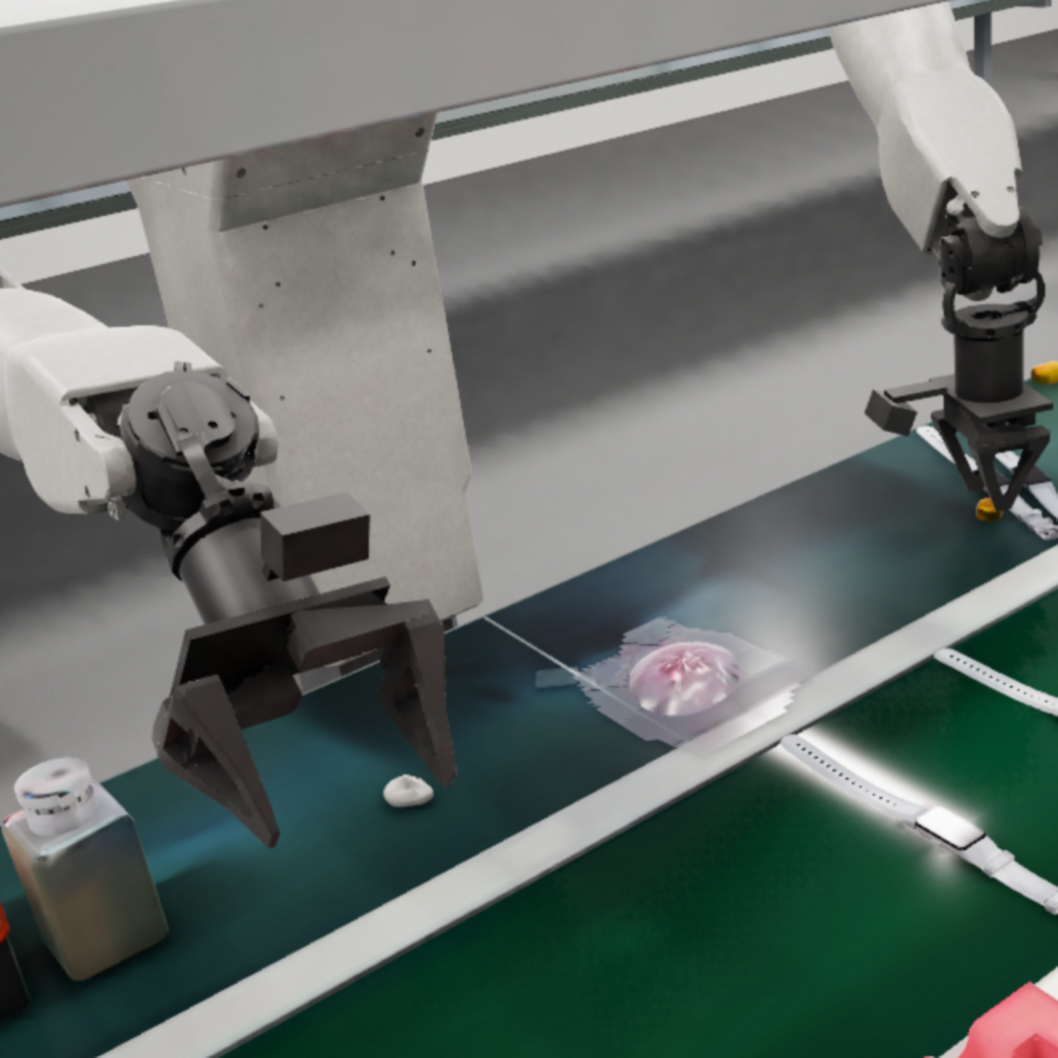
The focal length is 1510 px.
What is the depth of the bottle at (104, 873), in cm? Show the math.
True span ≈ 7.3 cm
Edge pixels: (29, 902), (146, 858)
Span in pixels = sqrt((146 - 29)^2 + (902 - 858)^2) = 125 px
Depth = focal length * true span / span in pixels = 1510 * 7.3 / 125 = 88.2 cm
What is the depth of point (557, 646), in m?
1.182
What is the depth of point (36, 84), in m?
0.359
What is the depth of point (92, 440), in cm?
75.6
